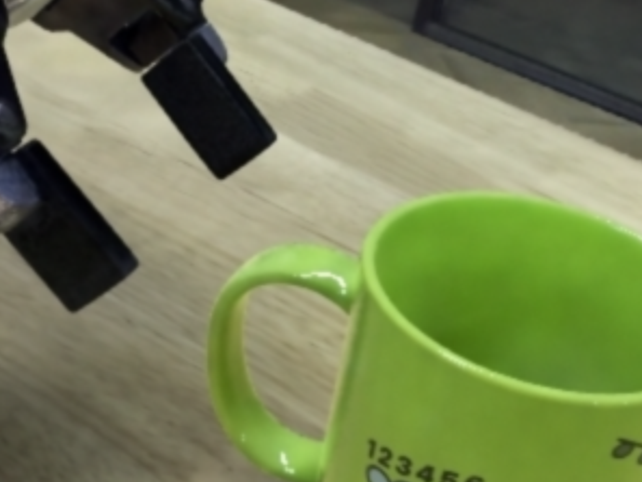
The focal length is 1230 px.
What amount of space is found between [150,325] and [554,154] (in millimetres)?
238

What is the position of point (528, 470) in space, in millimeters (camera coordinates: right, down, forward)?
(44, 48, 255)

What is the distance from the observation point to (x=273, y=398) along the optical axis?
382 millimetres

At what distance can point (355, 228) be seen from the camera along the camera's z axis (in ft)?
1.571

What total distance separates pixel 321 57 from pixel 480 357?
306mm

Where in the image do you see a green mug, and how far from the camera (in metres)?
(567, 355), 0.331 metres

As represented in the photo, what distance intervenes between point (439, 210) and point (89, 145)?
0.755 feet

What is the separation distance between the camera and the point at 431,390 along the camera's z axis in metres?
0.256

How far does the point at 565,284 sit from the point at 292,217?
175 mm

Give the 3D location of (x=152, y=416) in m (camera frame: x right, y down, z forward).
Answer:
(-0.050, 0.052, 0.366)

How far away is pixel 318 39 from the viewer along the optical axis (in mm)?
634

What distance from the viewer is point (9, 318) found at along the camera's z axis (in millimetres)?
396

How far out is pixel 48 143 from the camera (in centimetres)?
49.7

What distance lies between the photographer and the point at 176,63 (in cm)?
33.7

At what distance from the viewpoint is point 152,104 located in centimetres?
54.1
